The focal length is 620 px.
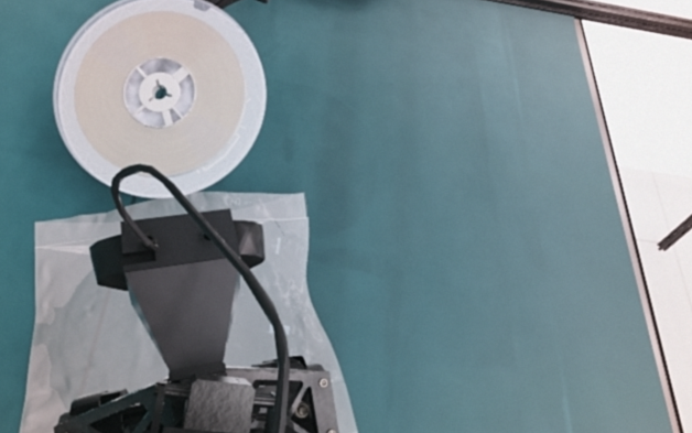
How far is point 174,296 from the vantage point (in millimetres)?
305

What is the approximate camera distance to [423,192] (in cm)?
61.5

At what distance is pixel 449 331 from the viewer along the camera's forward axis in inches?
21.12

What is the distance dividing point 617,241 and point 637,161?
118.9 cm

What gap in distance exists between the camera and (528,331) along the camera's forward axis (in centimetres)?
55.0

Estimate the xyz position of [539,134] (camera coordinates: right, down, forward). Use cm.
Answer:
(21.3, -9.0, 68.7)

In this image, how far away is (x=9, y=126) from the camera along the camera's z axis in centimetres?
57.3

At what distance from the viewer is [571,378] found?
0.532m

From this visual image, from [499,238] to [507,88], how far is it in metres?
0.211

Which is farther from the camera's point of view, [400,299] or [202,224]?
[400,299]

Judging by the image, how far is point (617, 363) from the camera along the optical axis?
54.8cm

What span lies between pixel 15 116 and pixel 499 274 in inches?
18.59

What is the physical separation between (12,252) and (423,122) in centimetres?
40.9

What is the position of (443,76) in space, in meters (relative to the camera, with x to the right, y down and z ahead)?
(0.111, -0.160, 0.712)

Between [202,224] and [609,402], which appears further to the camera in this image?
[609,402]

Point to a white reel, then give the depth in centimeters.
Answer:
(105, 62), 53.3 centimeters

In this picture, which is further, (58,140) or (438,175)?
(438,175)

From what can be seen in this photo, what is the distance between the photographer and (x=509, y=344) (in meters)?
0.540
